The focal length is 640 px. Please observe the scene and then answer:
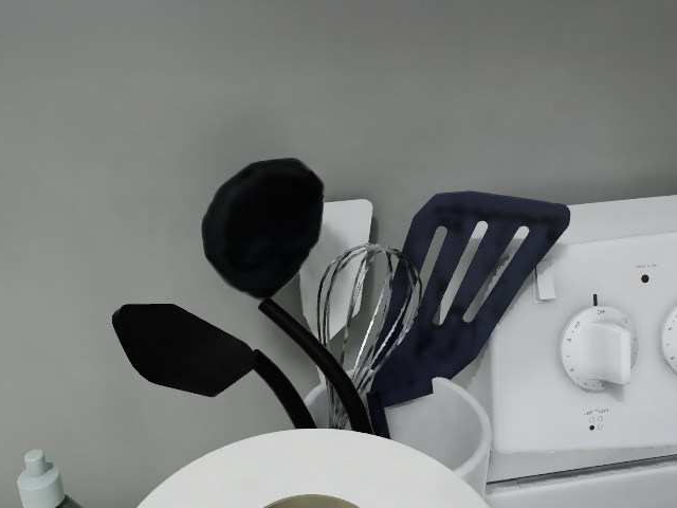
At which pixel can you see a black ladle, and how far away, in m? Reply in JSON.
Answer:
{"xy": [282, 218], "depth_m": 0.361}

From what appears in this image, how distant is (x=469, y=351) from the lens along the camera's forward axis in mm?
406

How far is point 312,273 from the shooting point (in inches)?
17.98

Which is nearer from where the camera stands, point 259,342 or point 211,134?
point 211,134

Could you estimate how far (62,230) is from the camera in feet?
1.45

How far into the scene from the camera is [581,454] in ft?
1.42

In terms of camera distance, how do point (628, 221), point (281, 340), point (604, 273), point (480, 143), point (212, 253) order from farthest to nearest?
point (281, 340) → point (480, 143) → point (628, 221) → point (604, 273) → point (212, 253)

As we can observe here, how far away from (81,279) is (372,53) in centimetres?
25.9

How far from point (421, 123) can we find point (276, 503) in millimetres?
334

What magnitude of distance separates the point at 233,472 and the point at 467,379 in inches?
11.21

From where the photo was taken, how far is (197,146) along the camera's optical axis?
43.7cm

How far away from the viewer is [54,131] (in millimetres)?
416

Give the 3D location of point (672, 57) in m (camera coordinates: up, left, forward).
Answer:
(0.148, -0.252, 0.481)

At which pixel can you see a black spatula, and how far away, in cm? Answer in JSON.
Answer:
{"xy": [176, 344], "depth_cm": 27.2}

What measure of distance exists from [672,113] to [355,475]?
43.6 cm

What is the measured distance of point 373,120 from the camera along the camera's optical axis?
454 millimetres

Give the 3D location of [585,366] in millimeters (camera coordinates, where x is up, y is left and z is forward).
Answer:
(-72, -158, 408)

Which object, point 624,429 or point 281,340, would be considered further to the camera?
point 281,340

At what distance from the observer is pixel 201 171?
44.4 cm

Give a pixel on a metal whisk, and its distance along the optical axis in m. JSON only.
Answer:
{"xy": [397, 253], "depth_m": 0.374}

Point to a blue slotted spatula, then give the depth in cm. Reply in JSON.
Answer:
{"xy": [392, 387], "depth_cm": 42.4}
